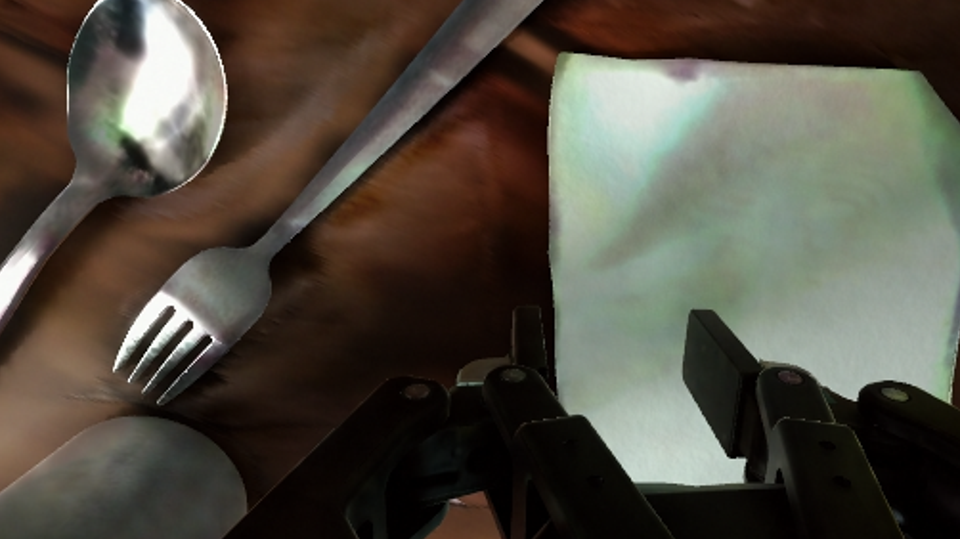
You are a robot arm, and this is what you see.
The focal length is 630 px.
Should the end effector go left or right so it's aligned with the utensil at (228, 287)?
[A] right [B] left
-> B
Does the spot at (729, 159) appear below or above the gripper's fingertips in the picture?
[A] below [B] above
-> B
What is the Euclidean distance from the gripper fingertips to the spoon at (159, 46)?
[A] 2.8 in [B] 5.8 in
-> B
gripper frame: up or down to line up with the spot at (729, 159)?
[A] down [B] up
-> B
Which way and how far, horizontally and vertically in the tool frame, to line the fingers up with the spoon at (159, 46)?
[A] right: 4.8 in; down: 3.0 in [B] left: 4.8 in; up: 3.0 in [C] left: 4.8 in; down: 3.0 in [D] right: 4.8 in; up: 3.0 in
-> B
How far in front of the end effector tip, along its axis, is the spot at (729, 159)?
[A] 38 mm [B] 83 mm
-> A
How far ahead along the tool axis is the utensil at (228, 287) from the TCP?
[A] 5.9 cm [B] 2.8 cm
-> B
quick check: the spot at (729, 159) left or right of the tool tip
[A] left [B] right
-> B
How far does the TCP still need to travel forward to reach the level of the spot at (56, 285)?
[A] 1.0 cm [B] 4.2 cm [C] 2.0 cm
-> B
